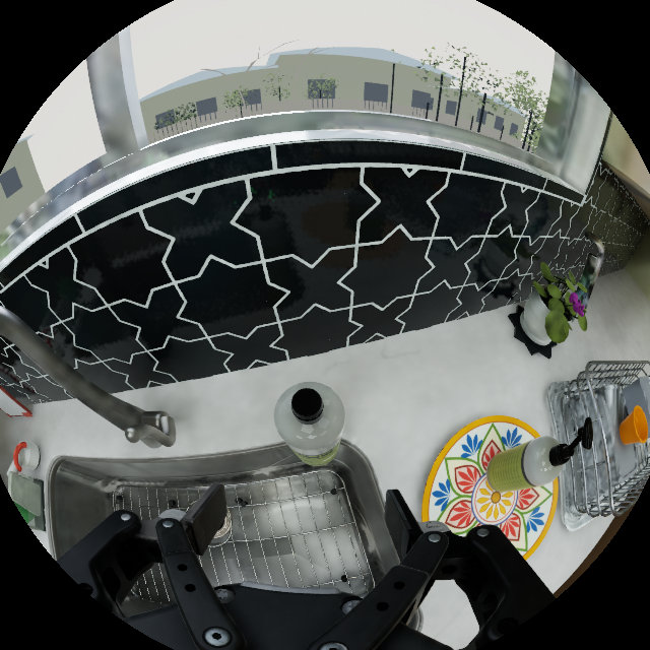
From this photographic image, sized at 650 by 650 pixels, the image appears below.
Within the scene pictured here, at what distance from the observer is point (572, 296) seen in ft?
0.896

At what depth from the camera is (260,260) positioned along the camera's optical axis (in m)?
0.253

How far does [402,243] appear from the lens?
0.929 feet

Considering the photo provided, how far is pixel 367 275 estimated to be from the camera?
0.312m

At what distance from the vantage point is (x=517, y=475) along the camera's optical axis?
0.677 ft

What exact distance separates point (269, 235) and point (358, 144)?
0.404 ft

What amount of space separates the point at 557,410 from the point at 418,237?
0.457 m

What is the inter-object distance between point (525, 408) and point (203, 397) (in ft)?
1.933

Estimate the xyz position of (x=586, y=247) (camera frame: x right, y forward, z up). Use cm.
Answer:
(78.0, 40.9, 23.2)

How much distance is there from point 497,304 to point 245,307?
53.5cm

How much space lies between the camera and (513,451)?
24.0 centimetres

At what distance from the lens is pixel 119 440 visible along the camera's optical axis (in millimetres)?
306

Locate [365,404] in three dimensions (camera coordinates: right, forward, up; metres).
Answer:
(0.063, 0.370, -0.125)

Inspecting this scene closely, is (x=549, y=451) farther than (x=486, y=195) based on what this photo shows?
No

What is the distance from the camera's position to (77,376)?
0.175 meters

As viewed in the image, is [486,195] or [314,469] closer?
[486,195]

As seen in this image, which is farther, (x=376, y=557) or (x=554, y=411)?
(x=376, y=557)
